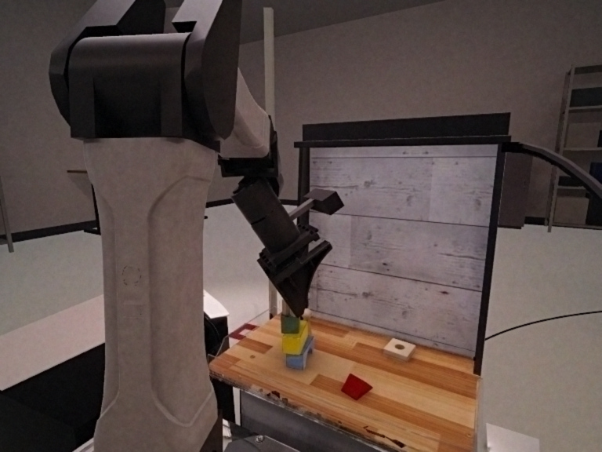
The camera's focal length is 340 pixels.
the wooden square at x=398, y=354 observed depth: 57.0 centimeters
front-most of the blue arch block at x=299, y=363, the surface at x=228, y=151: the surface at x=228, y=151
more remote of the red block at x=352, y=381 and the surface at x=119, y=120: the red block at x=352, y=381
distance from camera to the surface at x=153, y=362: 20.1 centimeters
